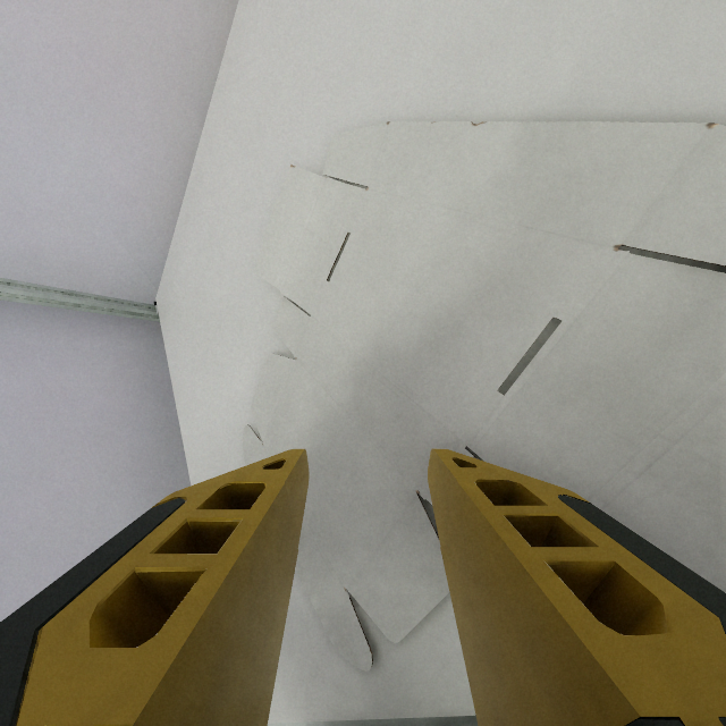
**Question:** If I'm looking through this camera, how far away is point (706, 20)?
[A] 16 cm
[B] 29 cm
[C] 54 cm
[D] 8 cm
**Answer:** D

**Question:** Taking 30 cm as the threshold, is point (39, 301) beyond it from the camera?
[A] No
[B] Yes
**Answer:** B

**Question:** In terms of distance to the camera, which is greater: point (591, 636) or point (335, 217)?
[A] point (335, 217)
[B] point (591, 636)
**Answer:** A

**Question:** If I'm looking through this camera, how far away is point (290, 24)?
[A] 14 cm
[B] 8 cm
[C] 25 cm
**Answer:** C

